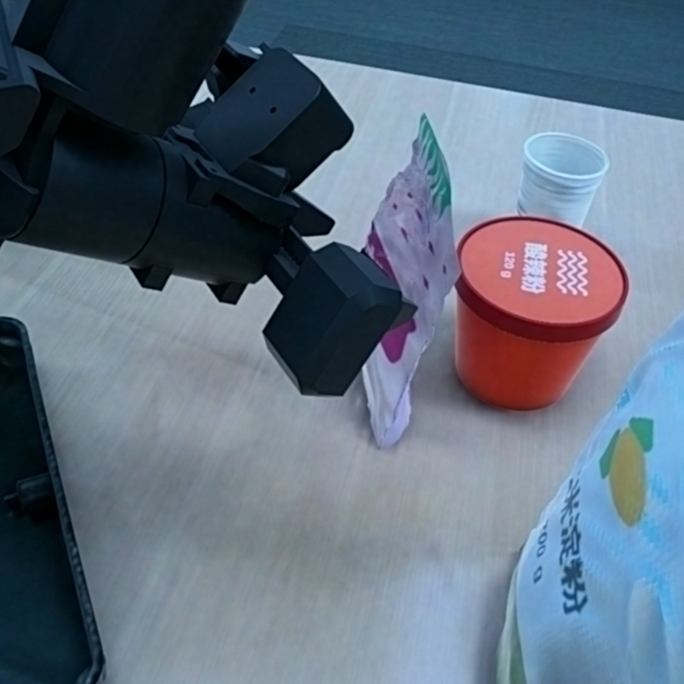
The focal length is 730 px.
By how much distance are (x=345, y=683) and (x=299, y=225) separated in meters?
0.258

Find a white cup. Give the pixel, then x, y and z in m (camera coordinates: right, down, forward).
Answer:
[574, 173], at (0.207, -0.151, 0.639)

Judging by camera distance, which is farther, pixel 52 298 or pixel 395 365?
pixel 52 298

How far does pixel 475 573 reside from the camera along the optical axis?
0.436 meters

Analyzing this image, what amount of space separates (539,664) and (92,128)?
0.919 ft

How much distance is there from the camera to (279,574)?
1.418 feet

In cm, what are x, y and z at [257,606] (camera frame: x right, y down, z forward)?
(-4.7, 14.9, 41.8)

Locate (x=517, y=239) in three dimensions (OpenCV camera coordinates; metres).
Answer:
(0.125, -0.073, 0.512)

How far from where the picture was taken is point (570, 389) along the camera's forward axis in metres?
0.546

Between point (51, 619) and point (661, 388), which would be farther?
point (51, 619)

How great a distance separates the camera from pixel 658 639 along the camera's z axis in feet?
0.813

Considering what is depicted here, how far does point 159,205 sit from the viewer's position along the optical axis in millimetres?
302

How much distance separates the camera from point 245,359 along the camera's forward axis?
0.555 m

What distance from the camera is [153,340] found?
1.851 feet

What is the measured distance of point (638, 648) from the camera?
255 millimetres

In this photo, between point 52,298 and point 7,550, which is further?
point 52,298

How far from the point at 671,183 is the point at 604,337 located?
28.5 centimetres

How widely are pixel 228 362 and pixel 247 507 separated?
0.417 ft
